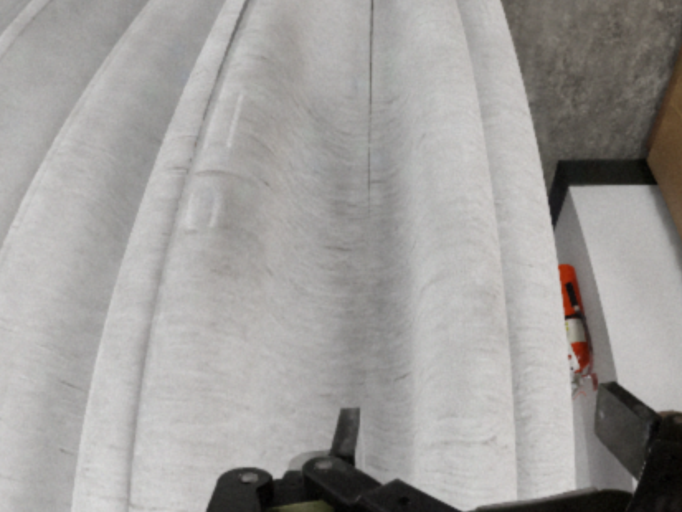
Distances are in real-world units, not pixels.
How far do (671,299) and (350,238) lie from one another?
1.549 m

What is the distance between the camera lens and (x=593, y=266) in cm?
147.0

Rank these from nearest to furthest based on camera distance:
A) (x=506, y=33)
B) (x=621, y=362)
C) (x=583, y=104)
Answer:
(x=506, y=33)
(x=621, y=362)
(x=583, y=104)

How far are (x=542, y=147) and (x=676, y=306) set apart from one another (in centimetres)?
83.5

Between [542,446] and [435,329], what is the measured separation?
8.7cm

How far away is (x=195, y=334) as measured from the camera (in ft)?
0.679

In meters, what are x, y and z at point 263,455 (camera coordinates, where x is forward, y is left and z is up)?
(0.222, 0.042, -0.104)

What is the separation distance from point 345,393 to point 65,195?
0.360 meters

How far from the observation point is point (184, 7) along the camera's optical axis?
24.69 inches

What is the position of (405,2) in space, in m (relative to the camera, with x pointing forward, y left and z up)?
(0.438, -0.066, 0.275)

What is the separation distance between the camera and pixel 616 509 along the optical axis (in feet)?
0.241

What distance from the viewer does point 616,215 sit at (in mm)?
1568

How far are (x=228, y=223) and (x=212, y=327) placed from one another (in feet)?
0.199

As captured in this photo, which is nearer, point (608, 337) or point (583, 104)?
point (608, 337)

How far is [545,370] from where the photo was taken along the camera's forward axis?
23.1 centimetres

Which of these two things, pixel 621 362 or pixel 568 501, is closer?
pixel 568 501

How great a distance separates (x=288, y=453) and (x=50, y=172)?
394 mm

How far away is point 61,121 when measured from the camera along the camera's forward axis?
0.604 m

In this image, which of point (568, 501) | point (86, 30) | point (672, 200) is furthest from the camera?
point (672, 200)

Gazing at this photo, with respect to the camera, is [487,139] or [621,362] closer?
[487,139]

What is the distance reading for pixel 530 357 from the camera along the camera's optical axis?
23.5 cm

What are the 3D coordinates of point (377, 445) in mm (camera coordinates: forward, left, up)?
(253, -20, -112)

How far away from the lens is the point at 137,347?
20.9 cm
